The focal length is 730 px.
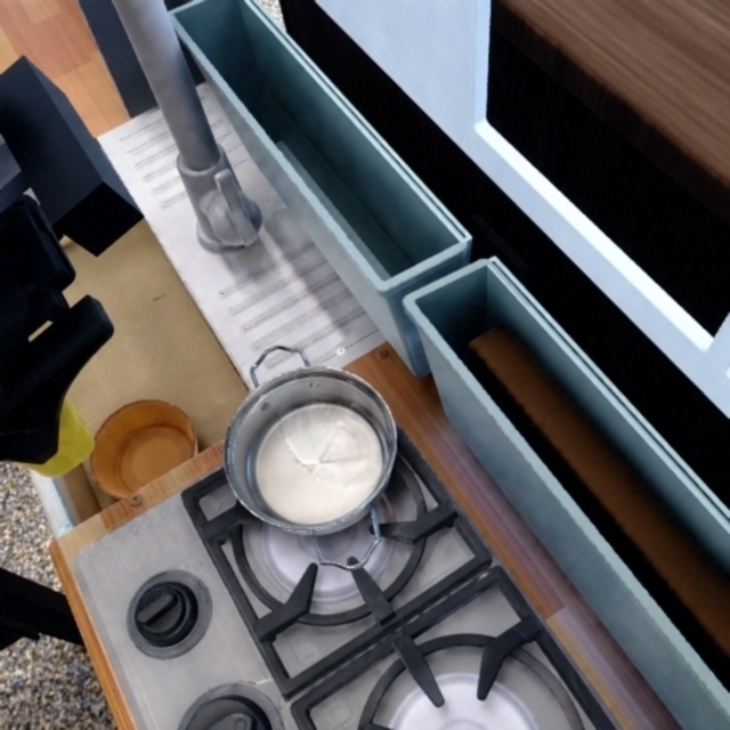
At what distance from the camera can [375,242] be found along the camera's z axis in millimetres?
461

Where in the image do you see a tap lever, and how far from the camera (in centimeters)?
[240, 227], 49.7 centimeters

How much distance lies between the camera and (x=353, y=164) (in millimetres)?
416

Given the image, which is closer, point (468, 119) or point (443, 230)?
point (468, 119)

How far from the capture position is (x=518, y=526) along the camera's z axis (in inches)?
17.15

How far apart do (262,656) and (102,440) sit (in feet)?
0.815

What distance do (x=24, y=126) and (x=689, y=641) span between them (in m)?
0.333

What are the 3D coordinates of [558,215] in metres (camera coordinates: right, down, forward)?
(0.067, -0.052, 0.253)

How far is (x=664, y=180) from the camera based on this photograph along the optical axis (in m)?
0.419

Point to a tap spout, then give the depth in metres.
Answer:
(149, 39), 0.410 metres

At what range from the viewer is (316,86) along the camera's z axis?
40.0 centimetres

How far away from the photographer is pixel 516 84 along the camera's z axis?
50.2 cm

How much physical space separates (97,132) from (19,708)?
729mm

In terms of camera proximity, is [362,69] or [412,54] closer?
[412,54]

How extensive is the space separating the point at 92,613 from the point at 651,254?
0.408 m

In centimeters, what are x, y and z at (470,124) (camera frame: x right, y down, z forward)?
(4.0, -9.0, 27.5)

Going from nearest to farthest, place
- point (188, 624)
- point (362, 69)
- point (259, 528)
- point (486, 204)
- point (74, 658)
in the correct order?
point (188, 624), point (259, 528), point (486, 204), point (362, 69), point (74, 658)

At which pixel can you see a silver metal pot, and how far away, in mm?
(274, 462), 439 mm

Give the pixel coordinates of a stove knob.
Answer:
(164, 625)

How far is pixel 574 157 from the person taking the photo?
0.484 metres

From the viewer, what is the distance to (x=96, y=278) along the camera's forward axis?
2.250 feet
